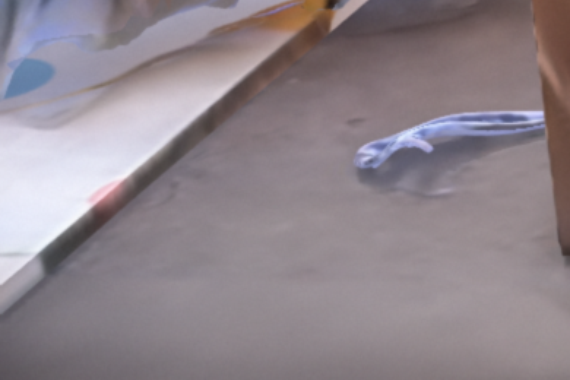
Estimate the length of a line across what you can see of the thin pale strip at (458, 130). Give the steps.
Real size ~ 9.1 cm
Endpoints: (355, 155), (539, 111)
Apparent size = sqrt((539 - 355)**2 + (155 - 111)**2) = 189 px
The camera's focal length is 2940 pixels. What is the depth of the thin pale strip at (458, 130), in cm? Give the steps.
Distance from the camera = focal length * real size / apparent size = 2940 * 9.1 / 189 = 141.6 cm
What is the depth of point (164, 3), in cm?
144.4
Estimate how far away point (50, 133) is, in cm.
138.8
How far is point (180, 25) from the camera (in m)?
1.517
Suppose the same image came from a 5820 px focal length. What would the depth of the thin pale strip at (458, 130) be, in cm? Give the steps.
Distance from the camera = focal length * real size / apparent size = 5820 * 9.1 / 189 = 280.2 cm
